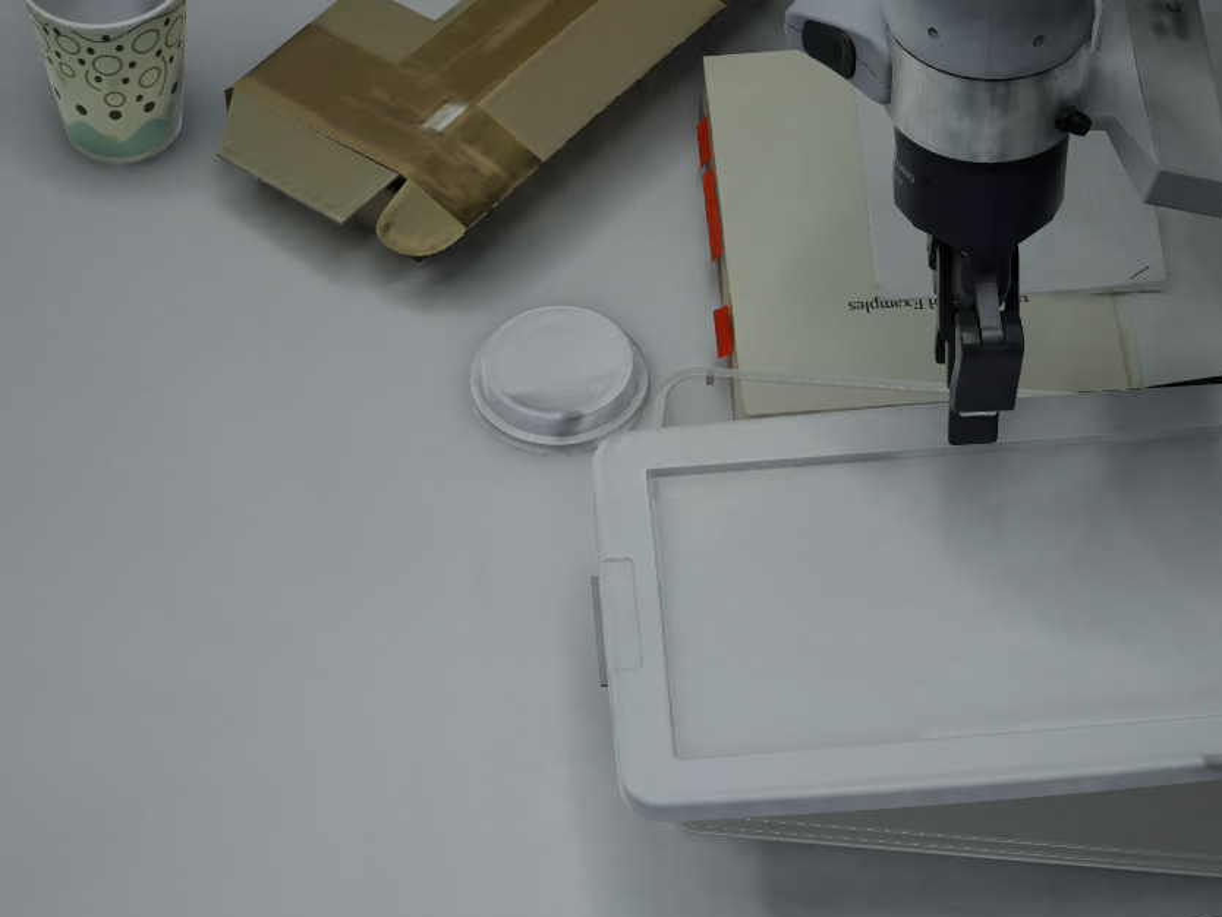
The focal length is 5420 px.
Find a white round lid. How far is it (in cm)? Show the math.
Position in the image: (529, 403)
Edge pixels: (467, 380), (650, 380)
Span in the image = 650 - 467 = 183 px
Physical span: about 8.8 cm
Distance from the camera = focal length * physical span / span in the image = 5420 * 8.8 / 183 = 260.6 cm
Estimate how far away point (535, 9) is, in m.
2.697
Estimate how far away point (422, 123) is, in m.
2.649
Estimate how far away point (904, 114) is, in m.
2.256
